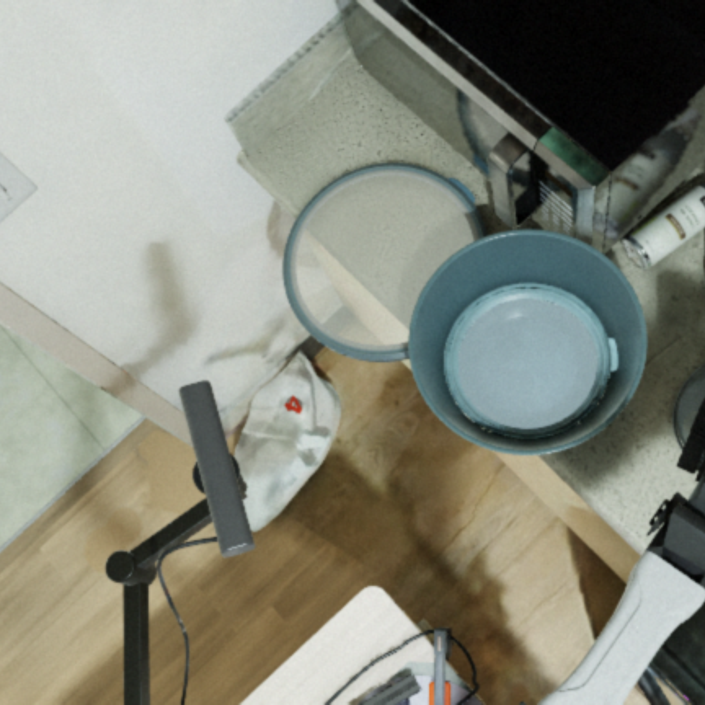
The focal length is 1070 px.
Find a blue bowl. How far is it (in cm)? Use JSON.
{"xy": [526, 250], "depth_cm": 141.5}
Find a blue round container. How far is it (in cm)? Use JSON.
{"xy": [563, 354], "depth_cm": 142.3}
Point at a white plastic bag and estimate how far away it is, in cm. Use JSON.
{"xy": [273, 452], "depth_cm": 220.0}
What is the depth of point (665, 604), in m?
0.948
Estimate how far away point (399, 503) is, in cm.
230.6
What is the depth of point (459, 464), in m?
2.309
